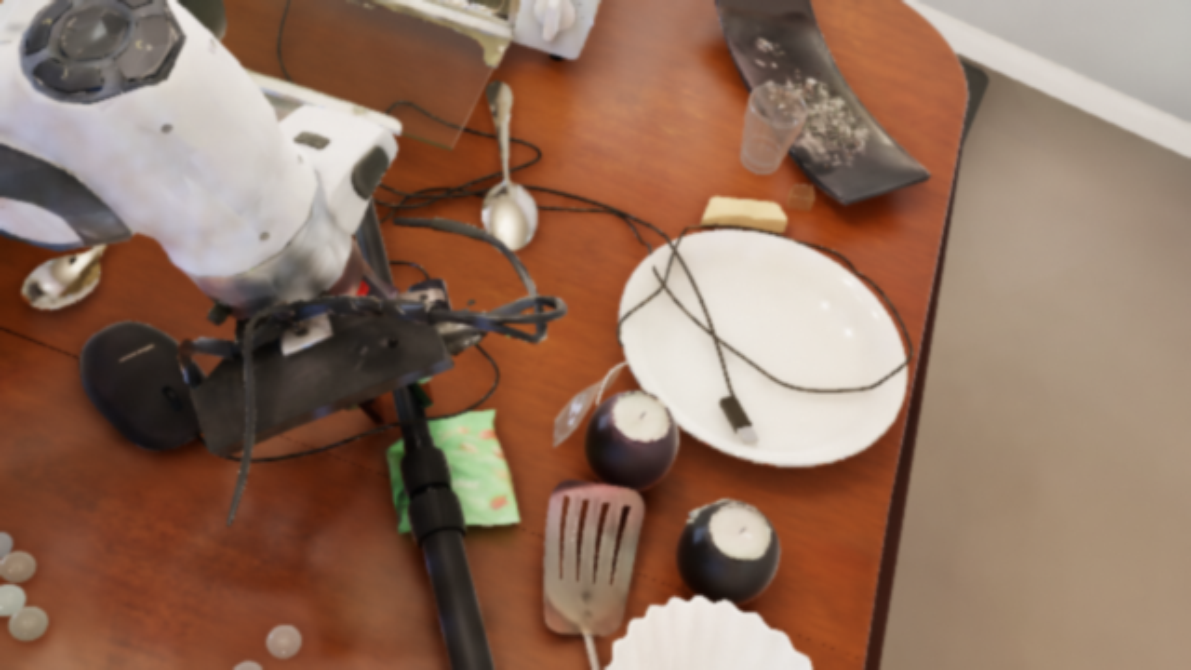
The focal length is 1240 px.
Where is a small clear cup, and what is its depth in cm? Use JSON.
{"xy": [760, 155], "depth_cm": 105.2}
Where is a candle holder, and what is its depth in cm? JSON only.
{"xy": [732, 548], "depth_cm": 76.6}
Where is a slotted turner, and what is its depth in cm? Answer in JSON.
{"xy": [600, 609], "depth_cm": 77.8}
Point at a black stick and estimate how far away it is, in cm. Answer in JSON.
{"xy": [440, 542], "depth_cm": 75.8}
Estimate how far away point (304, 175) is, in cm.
62.5
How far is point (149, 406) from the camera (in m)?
0.788
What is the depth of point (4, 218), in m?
0.609
